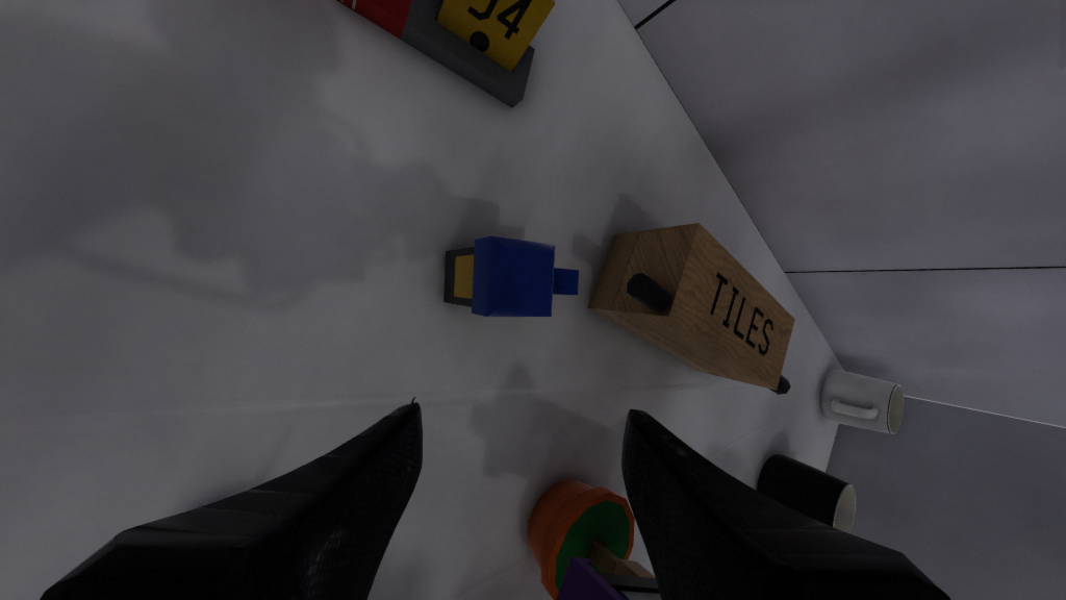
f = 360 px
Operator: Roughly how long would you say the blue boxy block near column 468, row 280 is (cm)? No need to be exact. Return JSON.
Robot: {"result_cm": 9}
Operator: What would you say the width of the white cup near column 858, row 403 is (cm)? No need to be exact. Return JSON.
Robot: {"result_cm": 9}
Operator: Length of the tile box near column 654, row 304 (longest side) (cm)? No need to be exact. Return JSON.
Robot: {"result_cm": 20}
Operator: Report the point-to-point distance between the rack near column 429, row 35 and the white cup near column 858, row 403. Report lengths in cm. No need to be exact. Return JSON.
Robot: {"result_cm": 78}
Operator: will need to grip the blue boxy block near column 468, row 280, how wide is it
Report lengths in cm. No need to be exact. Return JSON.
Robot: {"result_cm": 4}
